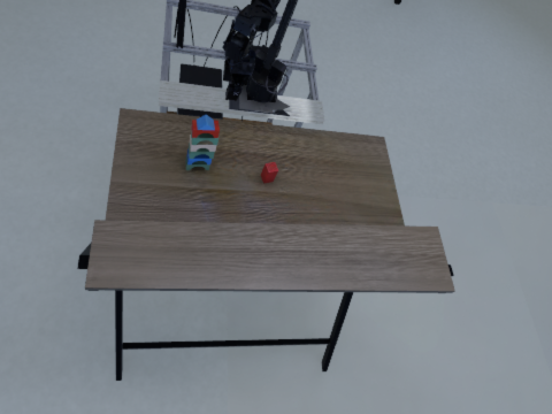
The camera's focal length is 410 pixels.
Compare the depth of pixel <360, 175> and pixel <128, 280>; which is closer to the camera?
pixel <128, 280>
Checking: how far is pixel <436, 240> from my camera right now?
1.016 metres
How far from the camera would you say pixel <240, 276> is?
0.845 metres
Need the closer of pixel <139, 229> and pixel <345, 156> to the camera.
pixel <139, 229>
